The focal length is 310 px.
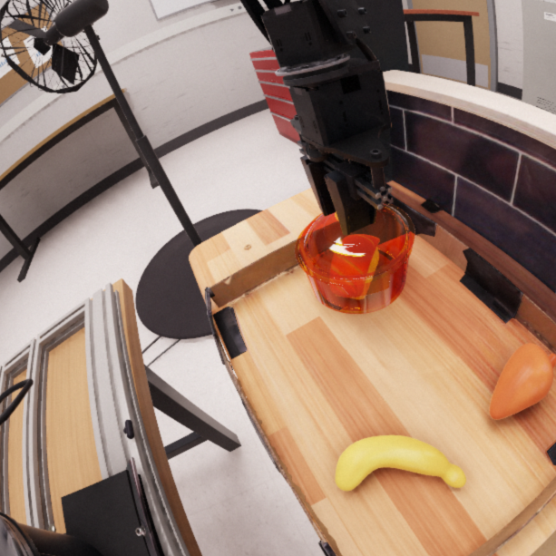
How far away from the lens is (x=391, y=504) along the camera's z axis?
0.428 feet

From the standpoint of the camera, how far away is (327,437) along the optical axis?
0.555 ft

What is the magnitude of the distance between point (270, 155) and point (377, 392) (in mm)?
1821

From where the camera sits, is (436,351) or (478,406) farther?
(436,351)

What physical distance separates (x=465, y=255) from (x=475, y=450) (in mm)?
145

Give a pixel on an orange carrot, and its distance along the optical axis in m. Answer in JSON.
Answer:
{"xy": [531, 380], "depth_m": 0.123}

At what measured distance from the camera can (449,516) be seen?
0.376 ft

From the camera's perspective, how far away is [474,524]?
106 millimetres

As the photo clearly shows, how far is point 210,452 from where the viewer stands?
69.1cm

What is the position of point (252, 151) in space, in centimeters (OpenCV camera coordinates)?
(-16.8, -82.3, 193.4)

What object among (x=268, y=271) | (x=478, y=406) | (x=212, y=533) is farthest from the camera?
(x=212, y=533)

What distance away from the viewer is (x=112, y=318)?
28.6 cm

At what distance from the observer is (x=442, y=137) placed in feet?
0.754

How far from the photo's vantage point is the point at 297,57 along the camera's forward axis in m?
0.130

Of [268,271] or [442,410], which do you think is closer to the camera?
[442,410]

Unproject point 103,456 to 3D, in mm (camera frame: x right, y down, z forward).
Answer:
(-133, 130, 183)

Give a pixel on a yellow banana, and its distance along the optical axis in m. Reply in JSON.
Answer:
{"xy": [370, 456], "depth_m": 0.138}

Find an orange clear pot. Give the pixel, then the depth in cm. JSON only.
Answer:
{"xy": [375, 291], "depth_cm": 18.7}

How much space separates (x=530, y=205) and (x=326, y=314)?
0.593ft

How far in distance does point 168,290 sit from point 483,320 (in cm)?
107.5
